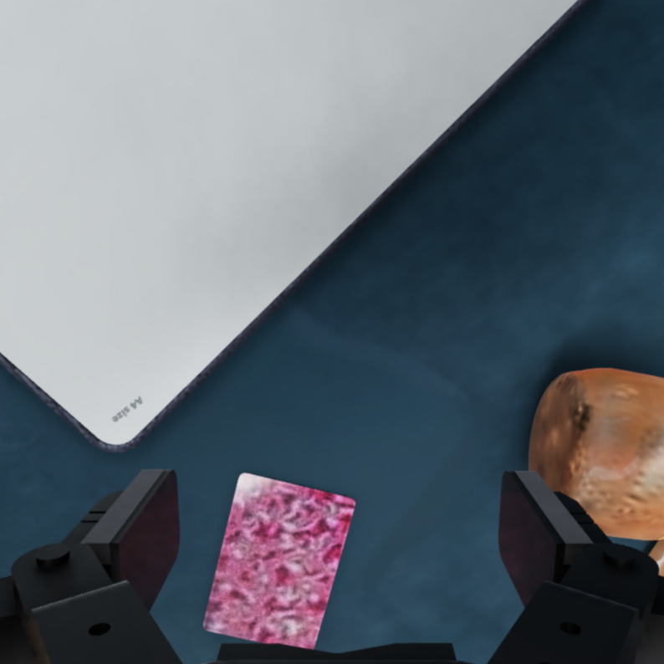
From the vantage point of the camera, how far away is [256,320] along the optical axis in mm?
272

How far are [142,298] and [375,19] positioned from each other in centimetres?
14.7

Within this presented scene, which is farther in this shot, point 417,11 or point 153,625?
point 417,11

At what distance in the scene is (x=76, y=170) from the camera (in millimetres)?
263

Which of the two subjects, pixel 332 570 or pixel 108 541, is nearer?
pixel 108 541

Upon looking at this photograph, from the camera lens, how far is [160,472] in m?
0.140

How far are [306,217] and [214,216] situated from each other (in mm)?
38

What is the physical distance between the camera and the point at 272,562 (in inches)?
11.63

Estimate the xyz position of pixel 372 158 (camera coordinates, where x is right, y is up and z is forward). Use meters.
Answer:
(0.017, 0.071, 0.260)

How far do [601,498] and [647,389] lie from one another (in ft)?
0.149

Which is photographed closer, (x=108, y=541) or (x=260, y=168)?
(x=108, y=541)

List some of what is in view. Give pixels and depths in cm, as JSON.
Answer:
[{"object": "pink card", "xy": [292, 533], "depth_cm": 29.3}]

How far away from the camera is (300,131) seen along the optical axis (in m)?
0.259

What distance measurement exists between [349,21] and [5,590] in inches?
9.03

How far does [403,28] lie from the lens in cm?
25.2

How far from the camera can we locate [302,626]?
0.302 m

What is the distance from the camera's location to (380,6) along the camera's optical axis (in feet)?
0.822

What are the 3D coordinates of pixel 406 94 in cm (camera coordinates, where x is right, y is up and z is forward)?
(3.0, 9.5, 25.6)
